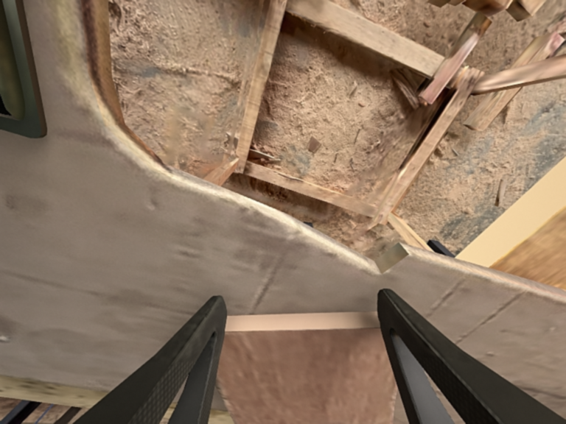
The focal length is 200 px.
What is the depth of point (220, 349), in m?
0.091
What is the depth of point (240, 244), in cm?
8.5
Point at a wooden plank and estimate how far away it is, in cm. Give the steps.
Location: (494, 107)
Opposite edges: (484, 98), (500, 112)
Apparent size = √((500 − 484)² + (112 − 98)²) = 21 px
True size ≈ 7.0 cm
Distance = focal length × true size ÷ apparent size = 200 × 7.0 ÷ 21 = 66.7 cm
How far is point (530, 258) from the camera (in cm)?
12.6
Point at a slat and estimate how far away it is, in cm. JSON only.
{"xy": [430, 97], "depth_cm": 65.4}
